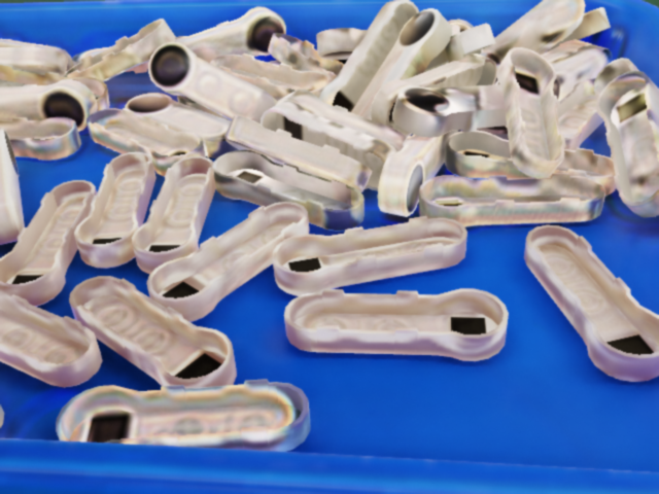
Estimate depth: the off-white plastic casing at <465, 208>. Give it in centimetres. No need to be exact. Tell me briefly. Looking through the camera, the off-white plastic casing at <465, 208> is about 23 cm away.
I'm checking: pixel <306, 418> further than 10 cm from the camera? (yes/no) Yes
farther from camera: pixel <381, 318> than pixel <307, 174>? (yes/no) No
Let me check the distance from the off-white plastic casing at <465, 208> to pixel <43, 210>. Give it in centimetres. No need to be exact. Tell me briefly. The 3D distance between the off-white plastic casing at <465, 208> and pixel <43, 210> comes to 13 cm.
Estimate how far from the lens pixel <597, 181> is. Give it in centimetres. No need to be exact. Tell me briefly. Relative to the camera, pixel <597, 181> sits at a depth of 24 cm.
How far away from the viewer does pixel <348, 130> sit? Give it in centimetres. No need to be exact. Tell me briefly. Pixel <348, 130> is at a depth of 26 cm.
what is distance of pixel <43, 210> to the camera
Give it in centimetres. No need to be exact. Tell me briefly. Pixel <43, 210> lies at roughly 24 cm from the camera.
